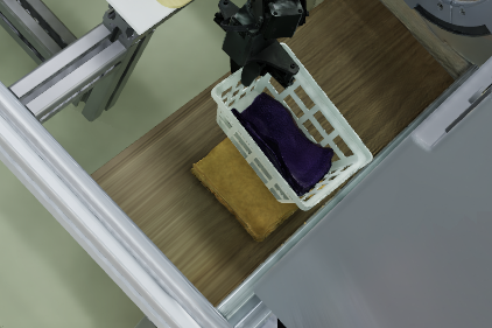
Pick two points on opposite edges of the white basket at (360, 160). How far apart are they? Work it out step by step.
True span ≈ 10.0 cm
Opposite edges: (246, 160), (327, 97)
Span in the image = √((327 - 246)² + (160 - 97)²) = 103 px
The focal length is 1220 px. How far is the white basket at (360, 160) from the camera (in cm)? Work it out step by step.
Depth = focal length × true span / span in the image = 1220 × 10.0 / 103 = 118.4 cm
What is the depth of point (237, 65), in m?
1.155
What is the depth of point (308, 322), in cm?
109.0
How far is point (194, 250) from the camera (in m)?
1.167
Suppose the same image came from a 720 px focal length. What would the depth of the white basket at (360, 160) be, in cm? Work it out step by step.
Depth = focal length × true span / span in the image = 720 × 10.0 / 103 = 69.9 cm
